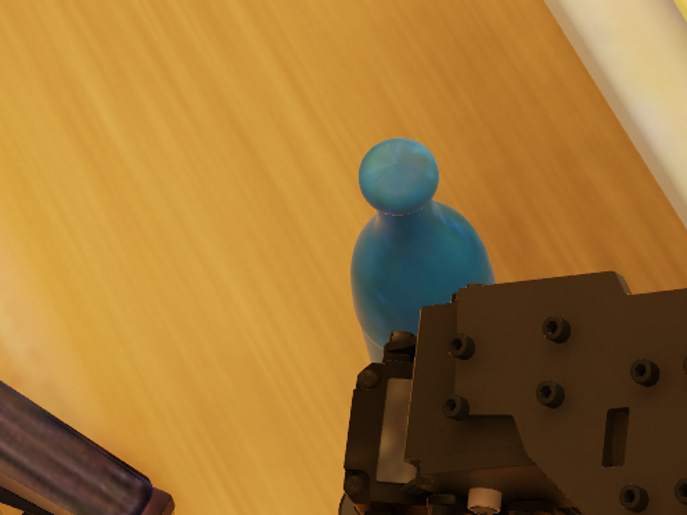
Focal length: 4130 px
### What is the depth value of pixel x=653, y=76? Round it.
Approximately 94 cm.

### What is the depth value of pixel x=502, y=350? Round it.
Approximately 77 cm.

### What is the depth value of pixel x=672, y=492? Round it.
Approximately 74 cm.

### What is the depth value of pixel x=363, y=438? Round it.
Approximately 83 cm.

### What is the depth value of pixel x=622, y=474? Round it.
Approximately 75 cm.

